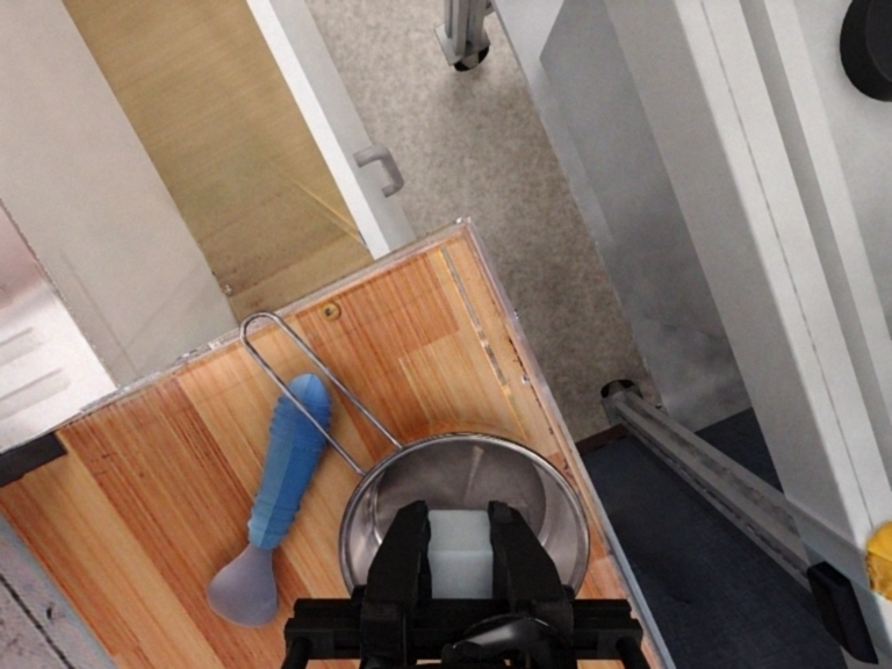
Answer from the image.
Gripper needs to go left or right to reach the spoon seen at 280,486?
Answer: left
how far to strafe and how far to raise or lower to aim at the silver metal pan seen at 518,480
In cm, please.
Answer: right by 2.8, up by 0.8
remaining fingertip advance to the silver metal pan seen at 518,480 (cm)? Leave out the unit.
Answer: 2.3
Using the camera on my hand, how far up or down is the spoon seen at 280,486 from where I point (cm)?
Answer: up by 0.9
